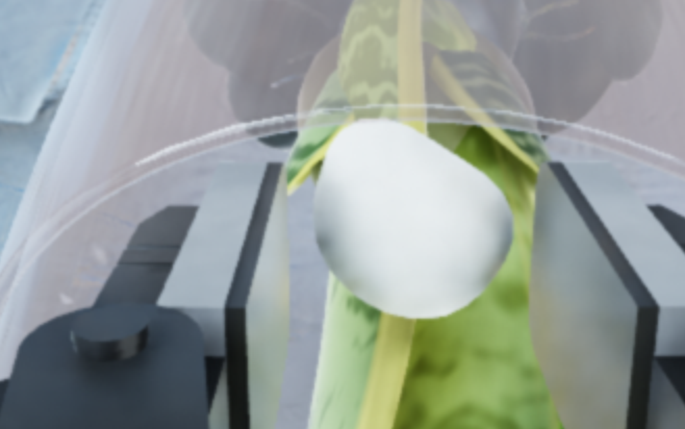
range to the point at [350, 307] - 13.4 cm
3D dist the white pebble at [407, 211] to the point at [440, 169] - 0.6 cm
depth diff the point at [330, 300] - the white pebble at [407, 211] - 3.8 cm
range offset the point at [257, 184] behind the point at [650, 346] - 2.3 cm
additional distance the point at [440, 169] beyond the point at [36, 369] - 4.2 cm
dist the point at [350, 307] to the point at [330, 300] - 0.9 cm
